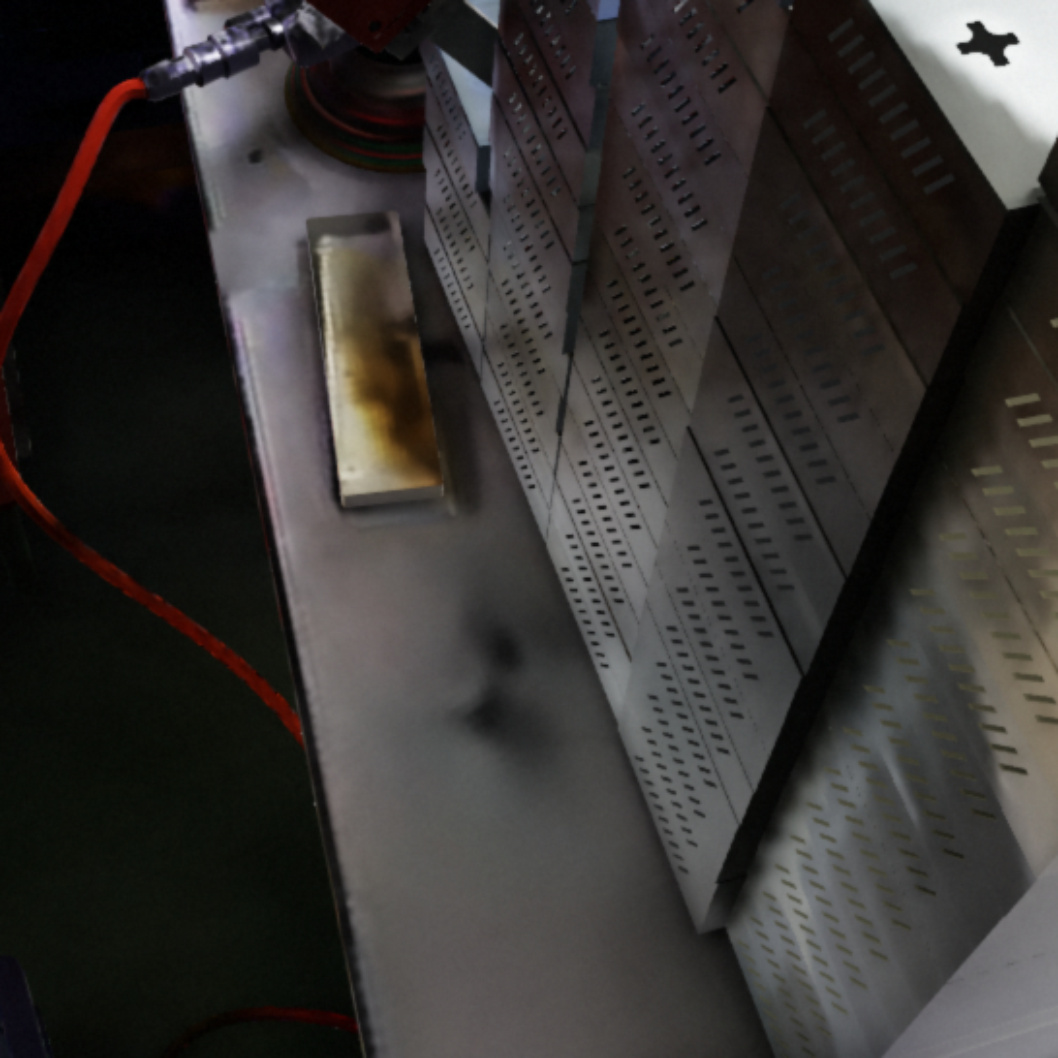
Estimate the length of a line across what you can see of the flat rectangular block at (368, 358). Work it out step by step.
True size ≈ 4.8 cm
Edges: (323, 364), (422, 351)
Size in the image = sqrt((422 - 323)^2 + (364 - 351)^2) = 100 px
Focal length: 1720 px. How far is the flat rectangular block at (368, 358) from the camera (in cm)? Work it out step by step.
Depth = focal length * true size / size in the image = 1720 * 4.8 / 100 = 82.6 cm
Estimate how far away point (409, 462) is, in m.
0.792
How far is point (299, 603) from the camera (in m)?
0.759
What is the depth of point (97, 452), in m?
1.472
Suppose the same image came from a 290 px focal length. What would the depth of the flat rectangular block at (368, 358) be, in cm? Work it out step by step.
Depth = focal length * true size / size in the image = 290 * 4.8 / 100 = 13.9 cm
